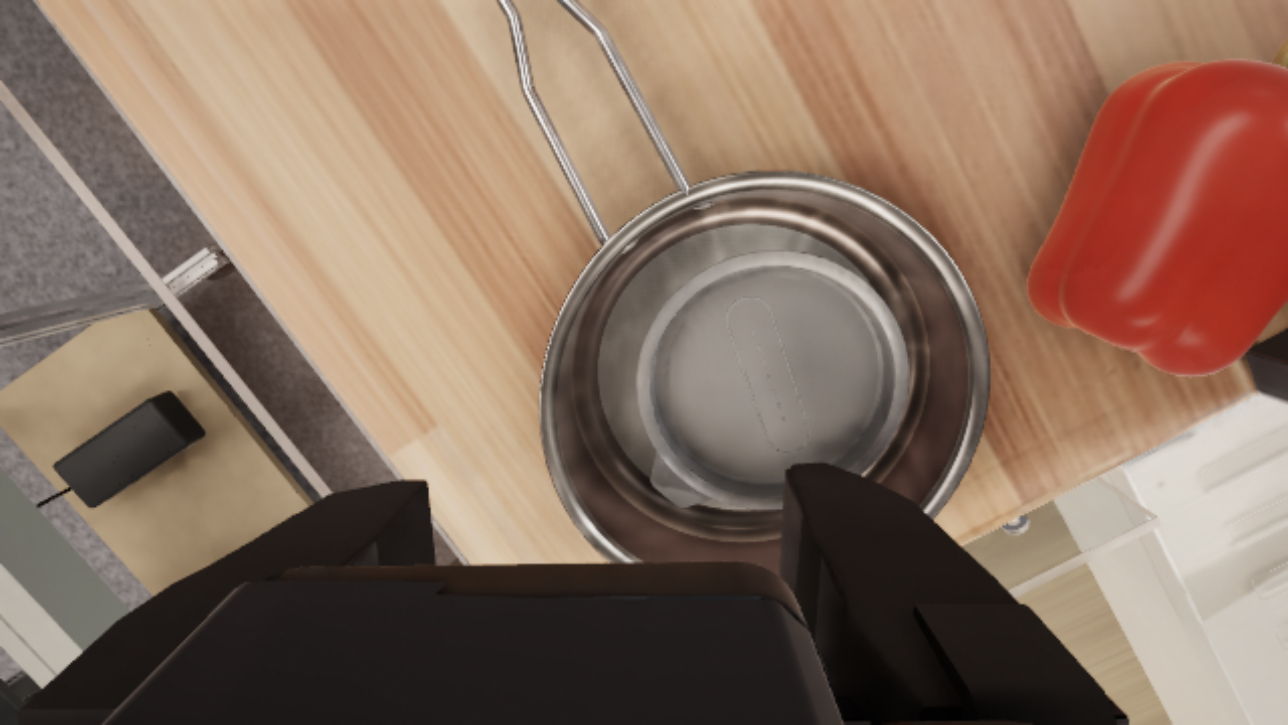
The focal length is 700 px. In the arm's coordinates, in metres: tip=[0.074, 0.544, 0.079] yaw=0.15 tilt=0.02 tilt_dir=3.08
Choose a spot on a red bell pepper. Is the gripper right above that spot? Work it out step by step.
Red bell pepper: pixel (1146, 240)
Where the gripper would land: (627, 389)
Error right in the picture ≈ 0.103 m
Error up in the picture ≈ 0.041 m
Picture right, in the arm's axes = (cos(yaw), sin(yaw)) = (cos(0.15), sin(0.15)) = (0.989, 0.149)
Picture up, in the arm's axes = (-sin(yaw), cos(yaw)) = (-0.149, 0.989)
Move = error right · picture right + error up · picture up = 0.103 · (0.989, 0.149) + 0.041 · (-0.149, 0.989) = (0.096, 0.056) m
Goal = tip + move = (0.074, 0.544) + (0.096, 0.056) = (0.170, 0.600) m
Distance to move = √(0.096² + 0.056²) = 0.111 m
Lined up (within 0.02 m)? 0.111 ≥ 0.02, so no
